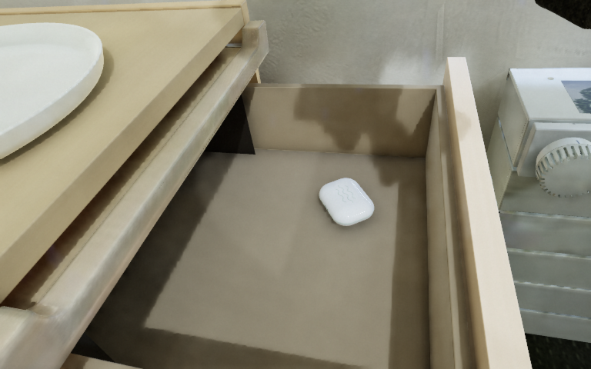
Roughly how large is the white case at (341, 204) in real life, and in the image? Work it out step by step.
Actual size ≈ 4.3 cm
Endpoints: (329, 212), (363, 190)
Size in the image = sqrt((363 - 329)^2 + (212 - 190)^2) = 40 px
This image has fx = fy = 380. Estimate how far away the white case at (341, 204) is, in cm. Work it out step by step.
Distance from the camera = focal length * actual size / size in the image = 380 * 4.3 / 40 = 40.9 cm
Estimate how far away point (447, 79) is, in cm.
38.7
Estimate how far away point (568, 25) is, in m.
0.451
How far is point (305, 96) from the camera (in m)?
0.434
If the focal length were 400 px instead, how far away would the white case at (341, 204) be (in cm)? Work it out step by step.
Distance from the camera = focal length * actual size / size in the image = 400 * 4.3 / 40 = 43.0 cm
